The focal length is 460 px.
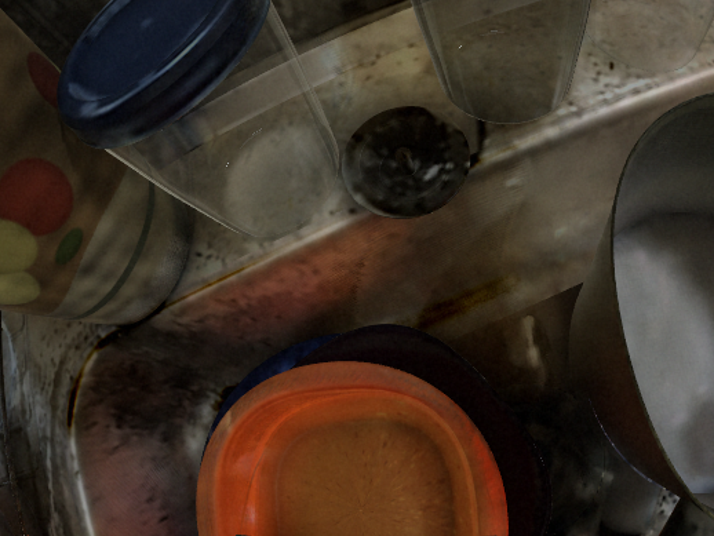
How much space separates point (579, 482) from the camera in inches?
9.24

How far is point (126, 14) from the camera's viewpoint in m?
0.138

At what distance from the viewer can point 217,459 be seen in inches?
8.95

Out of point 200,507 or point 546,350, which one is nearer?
point 200,507

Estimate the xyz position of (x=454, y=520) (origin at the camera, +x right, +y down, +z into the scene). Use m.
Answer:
(0.052, 0.138, 0.224)

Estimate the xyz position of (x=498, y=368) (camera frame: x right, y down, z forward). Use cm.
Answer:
(8.6, 6.1, 27.0)

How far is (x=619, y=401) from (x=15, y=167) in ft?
0.720

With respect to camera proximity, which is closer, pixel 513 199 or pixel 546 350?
pixel 513 199

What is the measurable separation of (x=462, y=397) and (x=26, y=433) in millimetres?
268

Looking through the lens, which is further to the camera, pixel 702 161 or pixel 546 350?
pixel 546 350

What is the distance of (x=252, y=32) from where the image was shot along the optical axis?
121 millimetres

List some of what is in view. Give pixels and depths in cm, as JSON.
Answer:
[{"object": "saucepan", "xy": [692, 341], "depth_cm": 20.0}, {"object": "sink strainer", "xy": [385, 152], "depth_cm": 21.0}, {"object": "clear jar", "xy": [262, 164], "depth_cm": 16.0}]

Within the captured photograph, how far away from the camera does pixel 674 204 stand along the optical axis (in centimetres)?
22.5

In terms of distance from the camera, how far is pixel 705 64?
0.591 feet

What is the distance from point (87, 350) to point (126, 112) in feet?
0.561

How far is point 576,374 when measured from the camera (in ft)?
0.726

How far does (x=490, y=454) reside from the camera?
7.63 inches

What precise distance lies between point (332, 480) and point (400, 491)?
4.0 cm
